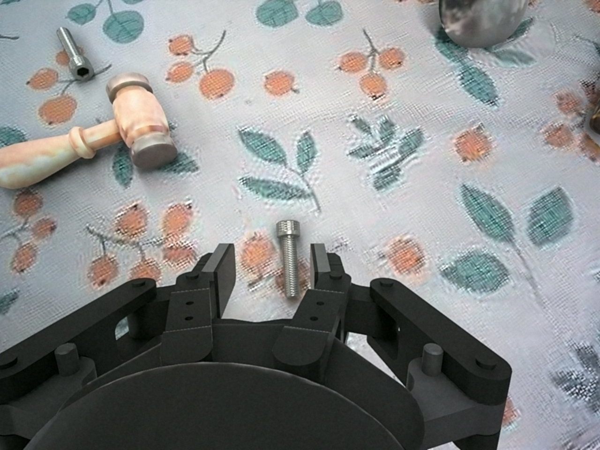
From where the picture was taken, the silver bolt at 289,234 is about 9.6 in away.
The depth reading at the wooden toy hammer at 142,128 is 9.9 in.
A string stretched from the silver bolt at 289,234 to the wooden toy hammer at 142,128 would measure 4.7 in.
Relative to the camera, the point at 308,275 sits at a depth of 9.9 in.
